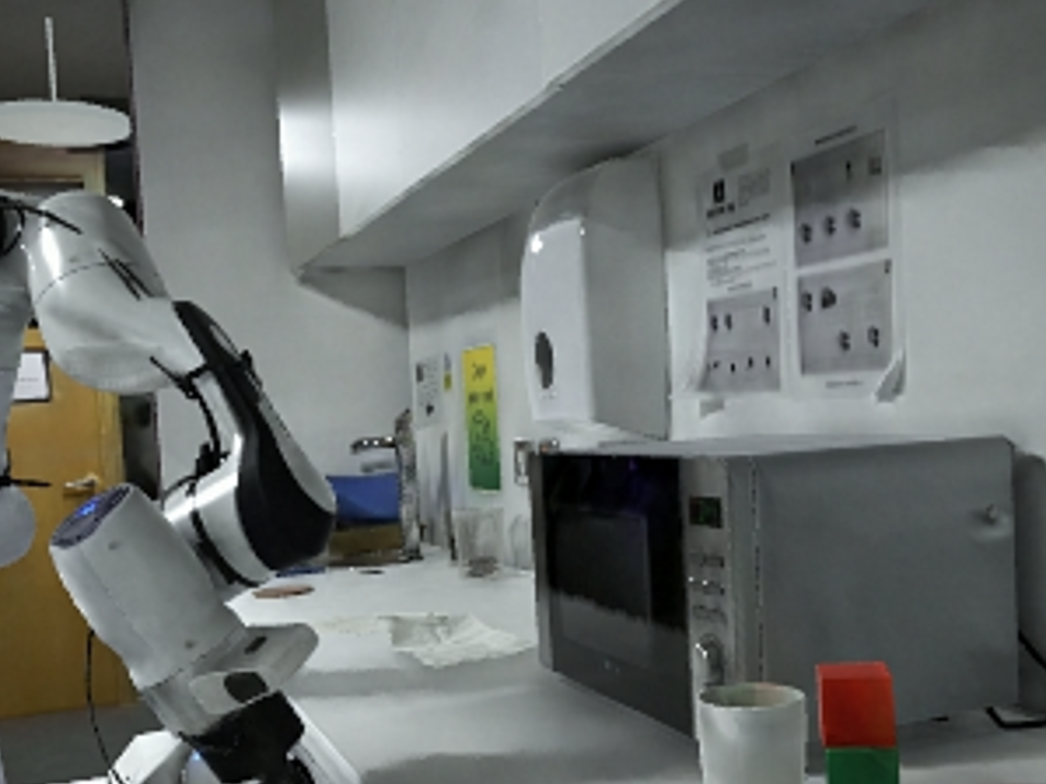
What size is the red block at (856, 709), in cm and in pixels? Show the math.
Physical span ≈ 5.7 cm
Edges: (854, 665), (858, 748)
Apparent span = √((858 - 854)² + (748 - 665)²) = 83 px
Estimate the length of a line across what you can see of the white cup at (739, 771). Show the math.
Physical span ≈ 6.4 cm
Edges: (703, 771), (804, 771)
Apparent span = 804 - 703 = 101 px
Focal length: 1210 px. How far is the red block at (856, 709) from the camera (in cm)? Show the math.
Depth = focal length × physical span / apparent span = 1210 × 5.7 / 83 = 83.1 cm
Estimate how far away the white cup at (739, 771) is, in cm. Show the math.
Depth = focal length × physical span / apparent span = 1210 × 6.4 / 101 = 76.7 cm
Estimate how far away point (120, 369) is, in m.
1.014
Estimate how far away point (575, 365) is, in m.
1.671
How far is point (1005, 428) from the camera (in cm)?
109.6
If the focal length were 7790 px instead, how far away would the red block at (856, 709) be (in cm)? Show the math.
Depth = focal length × physical span / apparent span = 7790 × 5.7 / 83 = 535.0 cm
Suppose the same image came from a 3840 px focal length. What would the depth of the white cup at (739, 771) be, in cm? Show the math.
Depth = focal length × physical span / apparent span = 3840 × 6.4 / 101 = 243.3 cm
